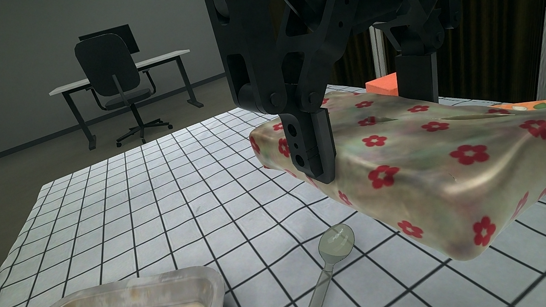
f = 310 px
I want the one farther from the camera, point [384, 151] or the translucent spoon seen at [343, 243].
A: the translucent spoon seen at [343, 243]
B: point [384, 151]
A: the translucent spoon seen at [343, 243]
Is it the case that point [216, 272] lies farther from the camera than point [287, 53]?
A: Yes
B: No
A: Yes
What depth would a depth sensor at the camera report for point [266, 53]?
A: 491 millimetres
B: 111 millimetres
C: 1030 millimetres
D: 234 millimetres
B: 111 millimetres
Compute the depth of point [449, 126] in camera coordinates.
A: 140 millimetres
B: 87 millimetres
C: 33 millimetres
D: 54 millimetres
A: 140 millimetres
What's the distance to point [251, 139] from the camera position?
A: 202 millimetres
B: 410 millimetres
A: 202 millimetres
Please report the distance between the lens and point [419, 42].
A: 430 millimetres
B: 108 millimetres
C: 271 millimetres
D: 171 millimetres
D: 171 millimetres
